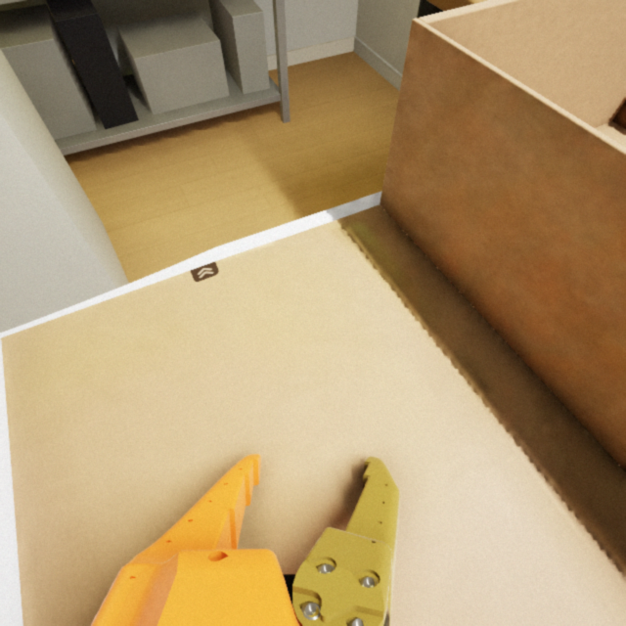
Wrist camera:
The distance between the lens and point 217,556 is 98 millimetres.
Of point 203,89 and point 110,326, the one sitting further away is point 203,89.
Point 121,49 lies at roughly 1556 millimetres from the camera.
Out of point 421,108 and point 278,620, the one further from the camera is point 421,108.
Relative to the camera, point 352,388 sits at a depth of 189 millimetres.
